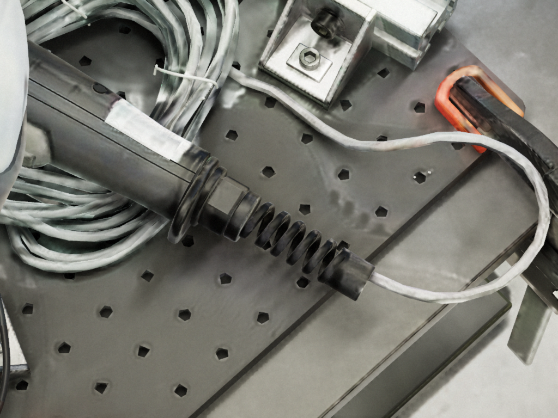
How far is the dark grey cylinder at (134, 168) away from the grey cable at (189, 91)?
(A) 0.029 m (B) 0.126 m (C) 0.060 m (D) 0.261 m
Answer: (C)
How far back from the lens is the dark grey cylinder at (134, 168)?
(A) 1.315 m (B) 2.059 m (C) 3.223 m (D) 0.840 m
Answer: (D)
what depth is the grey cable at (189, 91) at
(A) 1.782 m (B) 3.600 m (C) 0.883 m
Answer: (C)
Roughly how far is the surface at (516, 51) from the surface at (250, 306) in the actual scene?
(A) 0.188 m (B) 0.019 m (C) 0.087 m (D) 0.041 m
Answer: (A)
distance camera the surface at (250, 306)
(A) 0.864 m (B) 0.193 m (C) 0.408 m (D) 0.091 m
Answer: (A)
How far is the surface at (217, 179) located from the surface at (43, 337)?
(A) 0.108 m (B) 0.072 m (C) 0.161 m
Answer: (A)
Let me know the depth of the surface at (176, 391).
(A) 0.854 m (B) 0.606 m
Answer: (A)
